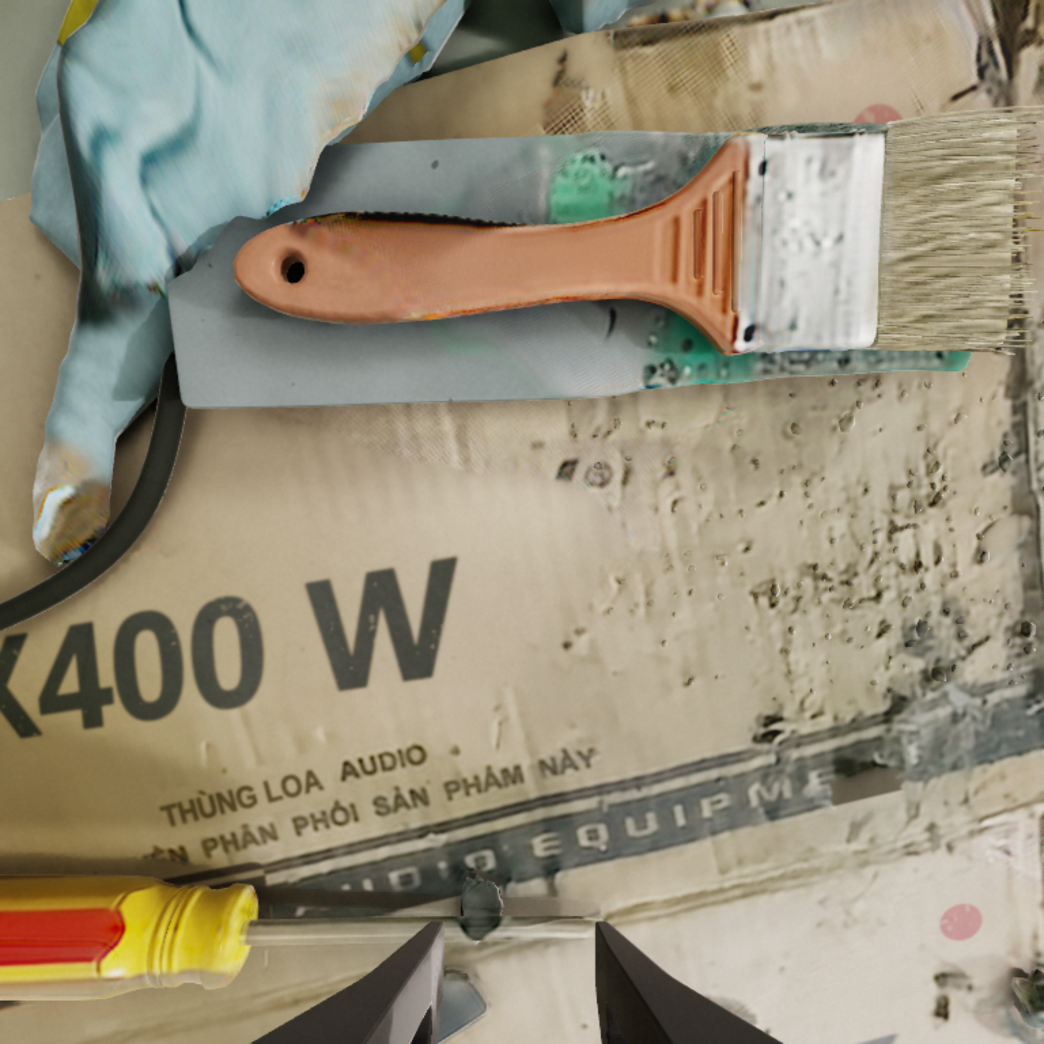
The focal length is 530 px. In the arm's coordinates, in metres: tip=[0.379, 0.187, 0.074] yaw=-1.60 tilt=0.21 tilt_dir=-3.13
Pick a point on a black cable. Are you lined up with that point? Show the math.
Black cable: pixel (152, 471)
Spot straight below the gripper: (518, 820)
Error right in the picture ≈ -0.089 m
Error up in the picture ≈ 0.100 m
Picture right, in the arm's axes = (cos(yaw), sin(yaw)) = (cos(-1.60), sin(-1.60)) = (-0.029, -1.000)
Picture up, in the arm's axes = (-sin(yaw), cos(yaw)) = (1.000, -0.029)
Move = error right · picture right + error up · picture up = -0.089 · (-0.029, -1.000) + 0.100 · (1.000, -0.029) = (0.103, 0.086) m
New position = tip + move = (0.379, 0.187) + (0.103, 0.086) = (0.482, 0.273) m
Length of the move = √(0.103² + 0.086²) = 0.134 m
Lined up (within 0.02 m)? 0.134 ≥ 0.02, so no
